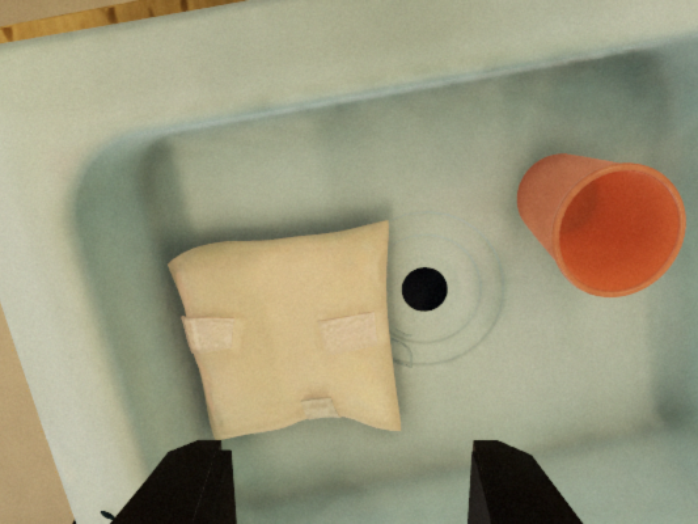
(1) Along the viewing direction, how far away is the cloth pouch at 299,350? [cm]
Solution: approx. 25.0 centimetres
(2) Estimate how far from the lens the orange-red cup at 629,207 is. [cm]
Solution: approx. 23.4 centimetres
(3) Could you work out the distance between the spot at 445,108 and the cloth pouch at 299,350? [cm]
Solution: approx. 10.0 centimetres
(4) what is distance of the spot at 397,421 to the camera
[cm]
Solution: approx. 26.9 centimetres
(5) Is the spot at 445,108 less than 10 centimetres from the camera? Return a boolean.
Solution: false
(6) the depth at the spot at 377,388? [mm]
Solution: approx. 258 millimetres
